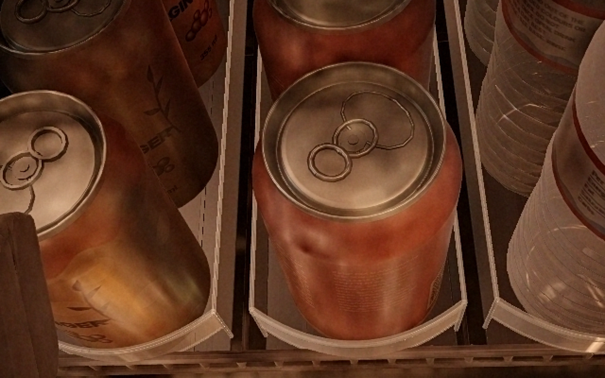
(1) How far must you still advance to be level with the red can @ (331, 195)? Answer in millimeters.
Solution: Around 81 mm forward.
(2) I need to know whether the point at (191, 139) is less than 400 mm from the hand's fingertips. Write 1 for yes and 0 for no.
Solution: 1
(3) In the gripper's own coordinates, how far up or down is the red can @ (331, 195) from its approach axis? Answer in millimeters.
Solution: Move the gripper 25 mm down.
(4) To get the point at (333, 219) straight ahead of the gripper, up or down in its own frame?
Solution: The gripper should go down.
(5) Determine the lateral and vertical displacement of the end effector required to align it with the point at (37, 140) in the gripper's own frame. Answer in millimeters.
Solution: Go 88 mm to the left and 17 mm down.
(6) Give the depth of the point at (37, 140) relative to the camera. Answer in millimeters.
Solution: Approximately 216 mm.
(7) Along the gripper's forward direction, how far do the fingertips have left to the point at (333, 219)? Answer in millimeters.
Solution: Roughly 72 mm ahead of the tips.
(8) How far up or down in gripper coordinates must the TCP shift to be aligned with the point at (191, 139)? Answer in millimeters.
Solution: In the gripper's own frame, the vertical correction needed to align with the point at (191, 139) is 44 mm down.
